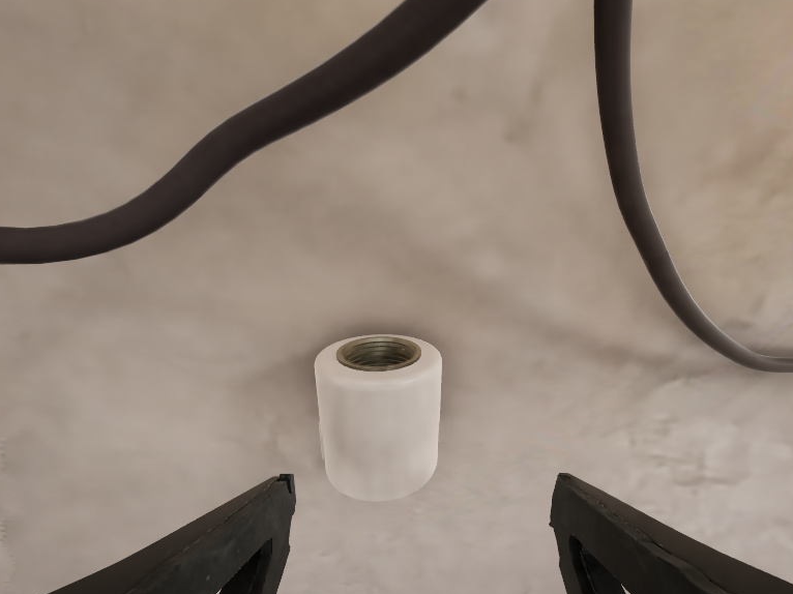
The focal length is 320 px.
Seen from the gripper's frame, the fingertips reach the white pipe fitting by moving 0.7cm left, 0.6cm up and 1.6cm forward.
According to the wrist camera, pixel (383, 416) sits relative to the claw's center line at 1.4cm up.
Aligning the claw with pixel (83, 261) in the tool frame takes 12.2cm left and 5.4cm up.
